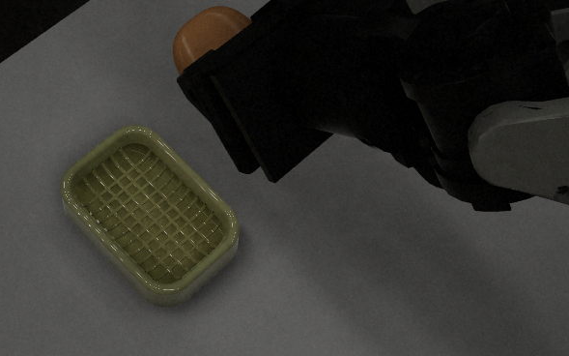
Input: What's the depth to point (103, 216)? A rough figure will do.
Output: 0.70 m
Input: What's the depth to the pale green soap dish @ (147, 229)? A rough figure will do.
Output: 0.68 m
Input: What's the depth to point (215, 307)? A rough figure will do.
Output: 0.68 m
Input: What's the depth to point (177, 193)? A rough figure will do.
Output: 0.71 m
Input: What's the depth to point (338, 352)? A rough figure will do.
Output: 0.68 m
Input: What's the depth to point (513, 219)? A rough figure will do.
Output: 0.74 m
Input: Give me the depth of point (254, 189). A rough figure will do.
Output: 0.72 m
